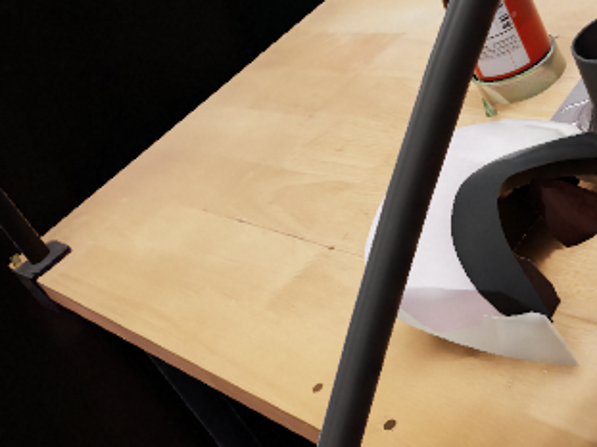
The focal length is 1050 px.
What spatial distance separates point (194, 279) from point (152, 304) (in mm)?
43

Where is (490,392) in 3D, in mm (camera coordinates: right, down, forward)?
(117, 103, 636)

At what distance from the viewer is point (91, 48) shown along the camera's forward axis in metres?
1.233

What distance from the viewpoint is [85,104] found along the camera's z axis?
1.241 meters

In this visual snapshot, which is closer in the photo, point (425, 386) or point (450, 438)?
point (450, 438)

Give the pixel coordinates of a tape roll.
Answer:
(517, 87)

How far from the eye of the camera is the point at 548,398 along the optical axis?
1.994ft

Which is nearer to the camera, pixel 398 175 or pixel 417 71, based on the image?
pixel 398 175

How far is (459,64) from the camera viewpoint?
0.096 m

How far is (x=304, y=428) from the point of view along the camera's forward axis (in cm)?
71.9

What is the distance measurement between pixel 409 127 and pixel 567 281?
0.607 meters

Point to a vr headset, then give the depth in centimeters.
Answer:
[473, 305], 64.0 centimeters

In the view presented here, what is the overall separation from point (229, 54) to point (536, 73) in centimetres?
55.6

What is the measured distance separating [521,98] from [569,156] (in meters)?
0.209

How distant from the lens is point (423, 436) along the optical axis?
2.086 feet

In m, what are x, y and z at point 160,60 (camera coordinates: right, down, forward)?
(-0.167, -0.199, 1.286)

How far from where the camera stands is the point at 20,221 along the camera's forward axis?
3.592 feet

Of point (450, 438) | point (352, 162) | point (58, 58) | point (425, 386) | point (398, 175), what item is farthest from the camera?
point (58, 58)

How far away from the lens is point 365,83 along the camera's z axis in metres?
1.084
